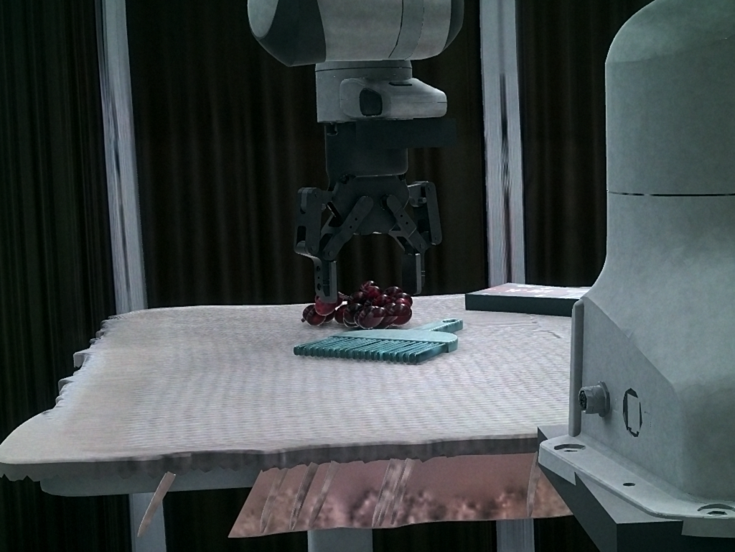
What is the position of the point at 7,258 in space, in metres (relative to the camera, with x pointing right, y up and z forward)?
(-0.354, 0.017, 1.470)

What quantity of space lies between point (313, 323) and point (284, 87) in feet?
1.608

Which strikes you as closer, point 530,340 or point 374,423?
point 374,423

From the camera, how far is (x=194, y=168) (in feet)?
5.928

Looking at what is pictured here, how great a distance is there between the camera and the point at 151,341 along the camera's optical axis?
135.1cm

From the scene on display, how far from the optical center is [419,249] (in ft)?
4.580

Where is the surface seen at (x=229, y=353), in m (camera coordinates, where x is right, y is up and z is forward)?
(-0.117, -0.066, 1.272)

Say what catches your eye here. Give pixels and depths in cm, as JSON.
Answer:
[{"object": "green brush", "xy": [356, 344], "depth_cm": 124.1}]

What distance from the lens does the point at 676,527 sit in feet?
2.123

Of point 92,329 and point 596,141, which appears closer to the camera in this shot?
point 92,329

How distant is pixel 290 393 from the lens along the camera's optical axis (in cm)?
108.0

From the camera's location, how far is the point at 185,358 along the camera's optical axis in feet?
4.108

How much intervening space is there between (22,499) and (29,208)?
0.968 feet

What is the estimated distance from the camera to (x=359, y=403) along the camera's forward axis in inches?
40.75

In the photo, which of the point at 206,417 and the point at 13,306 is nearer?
the point at 206,417

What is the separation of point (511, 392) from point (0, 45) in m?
0.692

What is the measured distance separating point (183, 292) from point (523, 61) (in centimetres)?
51.0

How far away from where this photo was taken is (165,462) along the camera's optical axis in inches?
35.29
